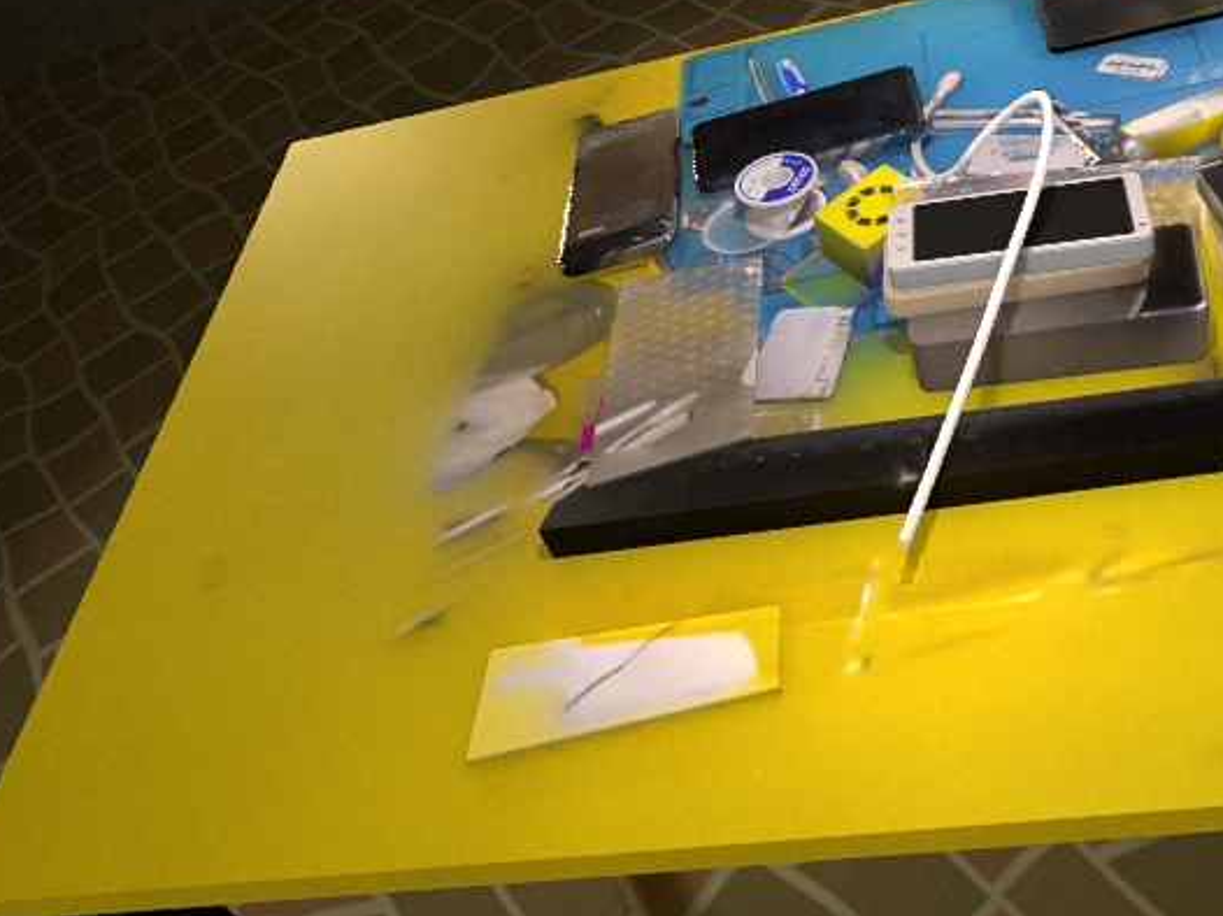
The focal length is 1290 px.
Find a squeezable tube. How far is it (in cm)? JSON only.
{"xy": [1152, 136], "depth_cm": 76.4}
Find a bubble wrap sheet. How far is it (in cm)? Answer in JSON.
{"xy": [656, 368], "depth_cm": 77.1}
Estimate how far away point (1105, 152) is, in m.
0.807
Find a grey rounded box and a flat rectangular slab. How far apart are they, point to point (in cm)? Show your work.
Grey rounded box: pixel (1045, 328), depth ≈ 67.1 cm
Flat rectangular slab: pixel (589, 700), depth ≈ 63.4 cm
Difference across the image ≈ 30.1 cm
Depth difference = 67.1 - 63.4 = 3.7 cm
Total distance = √(difference across the image² + depth difference²) = √(30.1² + 3.7²) = 30.3 cm
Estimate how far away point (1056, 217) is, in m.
0.677
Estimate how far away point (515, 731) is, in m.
0.634
